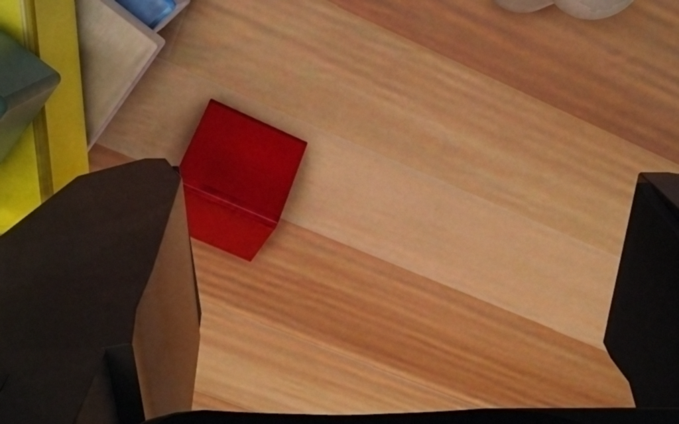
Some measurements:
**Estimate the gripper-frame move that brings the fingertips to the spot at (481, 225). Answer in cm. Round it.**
3 to the right; 7 down; 12 forward

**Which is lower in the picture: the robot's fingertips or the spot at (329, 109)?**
the robot's fingertips

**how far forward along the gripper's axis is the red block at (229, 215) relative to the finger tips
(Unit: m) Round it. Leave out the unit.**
0.10

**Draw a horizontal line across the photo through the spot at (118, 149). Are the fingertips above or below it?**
below

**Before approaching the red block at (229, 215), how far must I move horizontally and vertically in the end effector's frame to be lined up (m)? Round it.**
0.04 to the left; 0.05 down

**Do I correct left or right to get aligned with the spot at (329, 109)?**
left

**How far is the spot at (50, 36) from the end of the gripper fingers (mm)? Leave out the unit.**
91

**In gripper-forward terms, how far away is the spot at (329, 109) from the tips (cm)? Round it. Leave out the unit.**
12

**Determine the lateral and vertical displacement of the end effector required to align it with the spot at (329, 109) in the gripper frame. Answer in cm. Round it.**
1 to the left; 3 down

